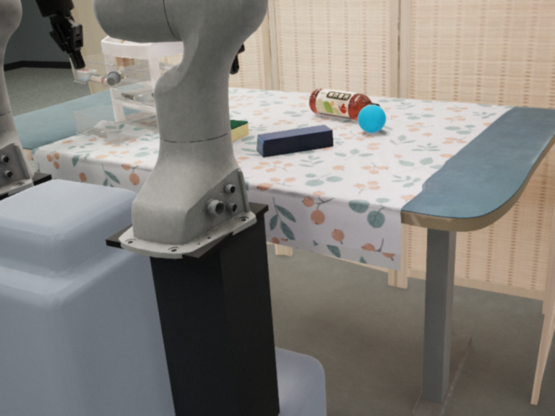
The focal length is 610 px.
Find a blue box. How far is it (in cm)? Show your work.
Pixel: (324, 138)
Edges: (256, 145), (332, 133)
Span in the image = sqrt((332 - 256)**2 + (145 - 133)**2) = 77 px
Real span ~ 16.4 cm
Depth = focal length * real span / span in the image = 610 * 16.4 / 77 = 129.9 cm
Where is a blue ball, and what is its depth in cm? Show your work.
Pixel: (369, 123)
Edges: (357, 118), (385, 118)
Span in the image = 385 - 357 = 28 px
Real span ~ 6.1 cm
Depth = focal length * real span / span in the image = 610 * 6.1 / 28 = 132.9 cm
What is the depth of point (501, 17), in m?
1.687
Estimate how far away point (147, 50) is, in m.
1.406
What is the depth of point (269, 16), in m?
2.089
